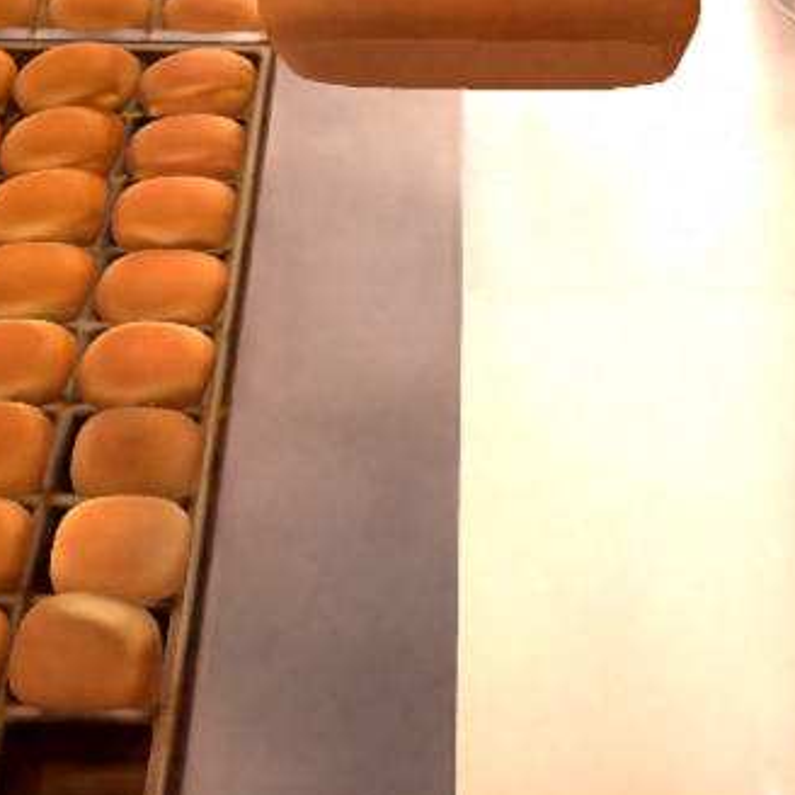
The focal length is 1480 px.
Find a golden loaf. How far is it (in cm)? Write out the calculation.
Position in the image: (166, 444)
Edges: (73, 451), (200, 455)
Apparent size = √((200 - 73)² + (455 - 451)²) = 127 px
True size ≈ 5.6 cm
Distance from the camera = focal length × true size / apparent size = 1480 × 5.6 / 127 = 65.3 cm
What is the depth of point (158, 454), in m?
0.646
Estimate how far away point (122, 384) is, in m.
0.676
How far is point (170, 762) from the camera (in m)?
0.568
